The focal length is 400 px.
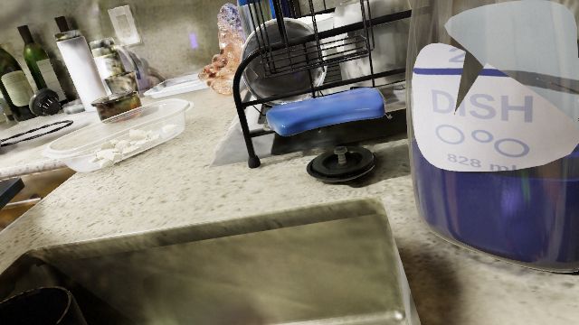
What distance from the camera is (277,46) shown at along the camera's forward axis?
1.472ft

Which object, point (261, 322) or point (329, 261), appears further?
point (261, 322)

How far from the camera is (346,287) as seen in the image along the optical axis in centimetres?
43.8

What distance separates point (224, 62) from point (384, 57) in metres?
0.65

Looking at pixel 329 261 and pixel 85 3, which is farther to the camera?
pixel 85 3

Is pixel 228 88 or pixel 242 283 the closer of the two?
pixel 242 283

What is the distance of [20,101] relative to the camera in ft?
4.11

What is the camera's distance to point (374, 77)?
46.2 centimetres

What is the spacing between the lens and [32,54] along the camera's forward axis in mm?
1240

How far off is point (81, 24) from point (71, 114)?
0.989ft

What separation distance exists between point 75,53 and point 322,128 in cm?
83.9

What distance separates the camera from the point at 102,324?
481mm

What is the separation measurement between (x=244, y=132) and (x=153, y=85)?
37.55 inches

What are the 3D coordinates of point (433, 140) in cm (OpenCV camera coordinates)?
(9.6, -1.5, 26.6)

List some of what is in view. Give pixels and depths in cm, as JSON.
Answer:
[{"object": "green bottle", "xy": [35, 55], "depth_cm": 124.7}, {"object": "white cylinder", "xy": [84, 84], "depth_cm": 111.8}, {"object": "blue sponge", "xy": [312, 115], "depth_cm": 38.4}, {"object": "clear oval tray", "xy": [148, 123], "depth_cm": 65.7}, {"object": "sink stopper", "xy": [357, 162], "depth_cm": 45.0}]

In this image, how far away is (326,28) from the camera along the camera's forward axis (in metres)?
0.70

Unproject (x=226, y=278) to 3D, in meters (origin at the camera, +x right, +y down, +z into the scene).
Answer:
(-0.069, 0.128, 0.443)

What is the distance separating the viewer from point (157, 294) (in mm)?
458
